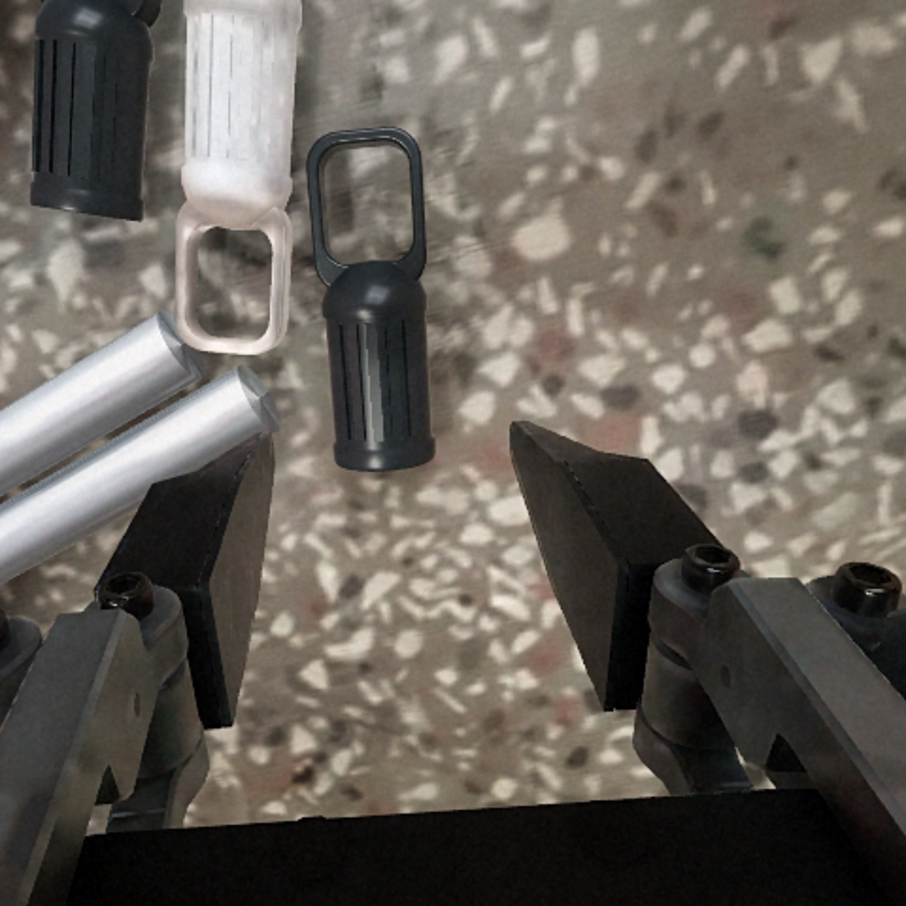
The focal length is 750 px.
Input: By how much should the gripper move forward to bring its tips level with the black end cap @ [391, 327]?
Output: around 1.9 inches
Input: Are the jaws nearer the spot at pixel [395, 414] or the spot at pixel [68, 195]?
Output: the spot at pixel [395, 414]
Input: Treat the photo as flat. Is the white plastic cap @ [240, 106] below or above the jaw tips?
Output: above
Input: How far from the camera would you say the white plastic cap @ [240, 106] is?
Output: around 6.7 inches
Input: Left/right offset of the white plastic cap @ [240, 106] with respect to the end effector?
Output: left: 1.3 inches
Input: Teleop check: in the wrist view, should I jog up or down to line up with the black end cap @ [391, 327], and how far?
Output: up: 0.3 inches
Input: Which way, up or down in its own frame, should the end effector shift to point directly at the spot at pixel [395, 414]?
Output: down
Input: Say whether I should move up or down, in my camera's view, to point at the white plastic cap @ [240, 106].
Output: up
